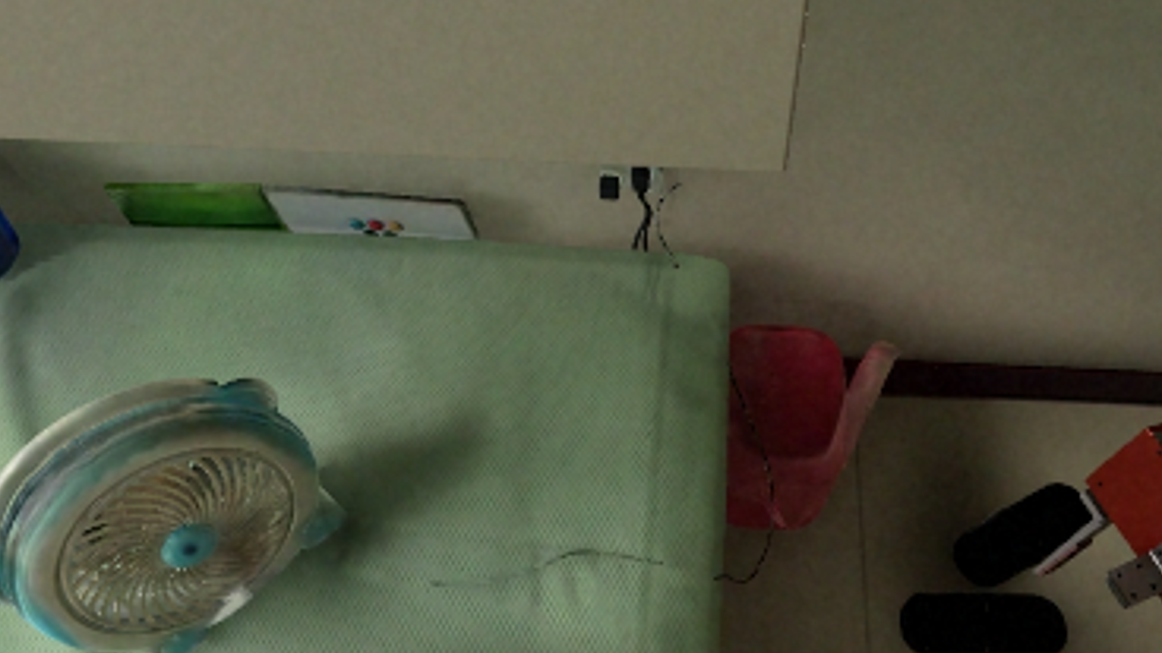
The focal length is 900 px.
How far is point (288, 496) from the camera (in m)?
0.863
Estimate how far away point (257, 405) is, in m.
0.829
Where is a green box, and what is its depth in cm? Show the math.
Pixel: (228, 197)
Edges: (110, 201), (274, 208)
Size in the image = √((274 - 110)² + (208 - 201)²) = 164 px
Real size ≈ 20.6 cm
Depth = focal length × real size / size in the image = 900 × 20.6 / 164 = 113.0 cm
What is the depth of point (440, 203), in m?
1.133
